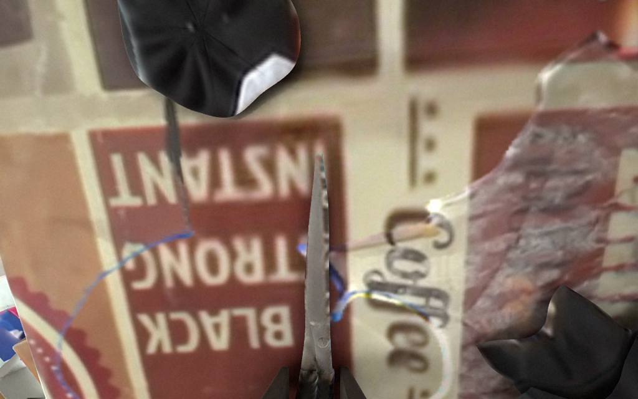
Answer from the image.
The range from the camera to the spot at <500, 164> is 0.092 m.
Measured point to point, the spot at <228, 321> and the black handled scissors located at <318, 284> are 0.044 m apart.
From the lens, the black handled scissors located at <318, 284> is about 0.093 m away.
From the camera's viewpoint, the farther of the spot at <84, 47> and the spot at <627, 321> is the spot at <627, 321>.
